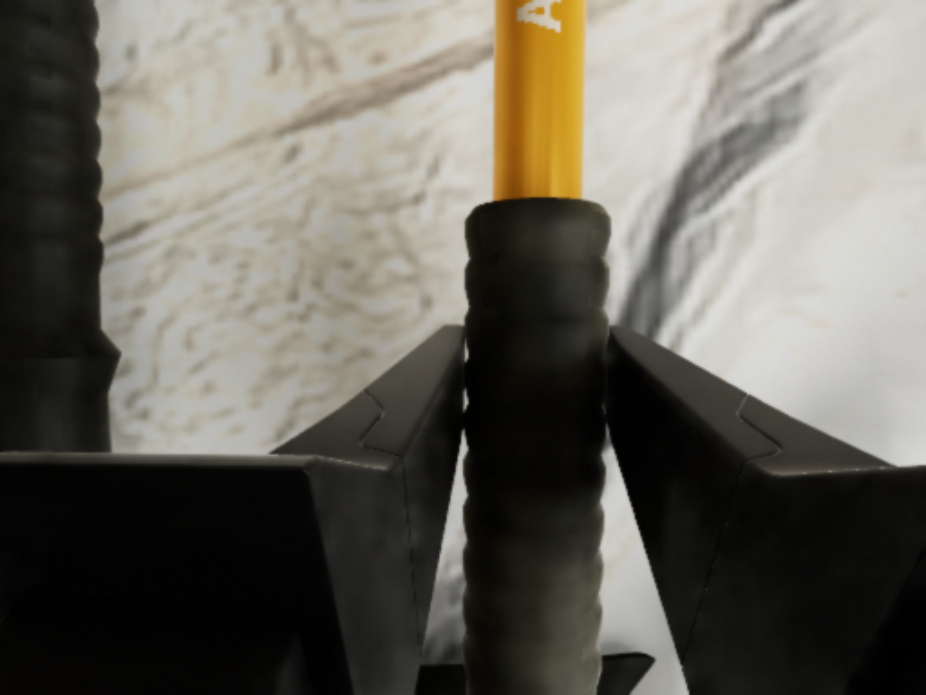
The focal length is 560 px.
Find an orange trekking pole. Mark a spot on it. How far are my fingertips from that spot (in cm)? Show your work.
Where the fingertips would meet: at (521, 350), depth ≈ 11.1 cm
Orange trekking pole: at (512, 449), depth ≈ 9.4 cm
Ahead = object depth − fingertip depth = 9.4 − 11.1 = -1.7 cm
Right of the fingertips ≈ -0.3 cm
Down from the fingertips ≈ 1.7 cm
Distance = √(ahead² + right² + down²) = √((-1.7)² + (-0.3)² + 1.7²) = 2.4 cm
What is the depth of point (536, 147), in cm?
9.5
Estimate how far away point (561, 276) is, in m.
0.091
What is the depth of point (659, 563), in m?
0.083
